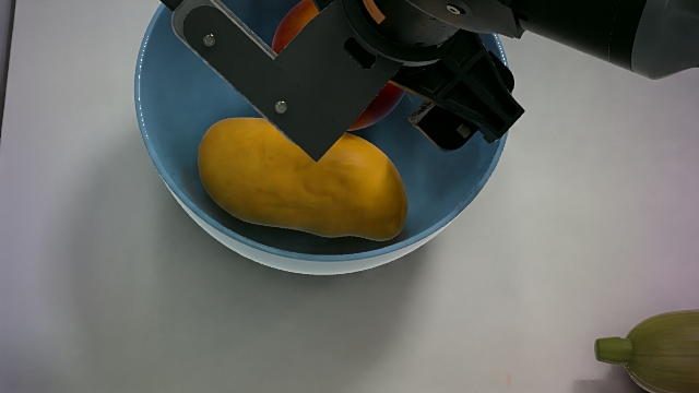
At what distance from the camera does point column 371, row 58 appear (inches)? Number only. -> 30
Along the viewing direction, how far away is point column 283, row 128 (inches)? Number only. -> 29
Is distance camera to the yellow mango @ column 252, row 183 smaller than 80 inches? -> Yes.
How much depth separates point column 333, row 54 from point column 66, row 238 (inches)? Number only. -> 7
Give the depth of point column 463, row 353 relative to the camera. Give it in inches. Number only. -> 35
